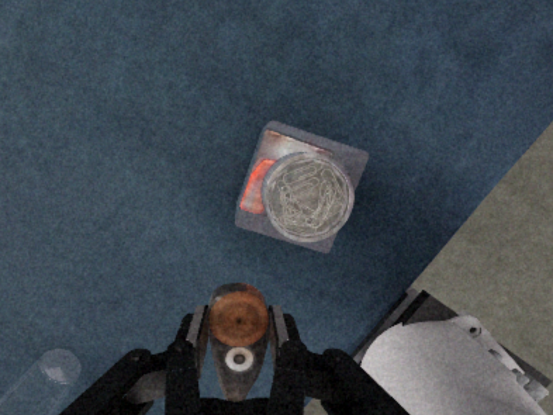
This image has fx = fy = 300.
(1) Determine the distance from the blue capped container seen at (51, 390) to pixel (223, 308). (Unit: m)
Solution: About 0.268 m.
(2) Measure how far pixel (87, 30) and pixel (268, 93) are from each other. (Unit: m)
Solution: That's roughly 0.187 m.
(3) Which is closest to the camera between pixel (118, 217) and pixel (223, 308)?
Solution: Pixel (223, 308) is the nearer one.
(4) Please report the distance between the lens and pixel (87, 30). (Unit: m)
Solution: 0.278 m.
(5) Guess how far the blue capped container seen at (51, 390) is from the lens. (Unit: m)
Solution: About 0.293 m from the camera.
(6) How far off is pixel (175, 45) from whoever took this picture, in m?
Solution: It's about 0.291 m away.
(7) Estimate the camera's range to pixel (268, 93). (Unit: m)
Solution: Looks like 0.312 m.
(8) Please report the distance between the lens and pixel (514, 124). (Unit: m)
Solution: It's 0.352 m away.
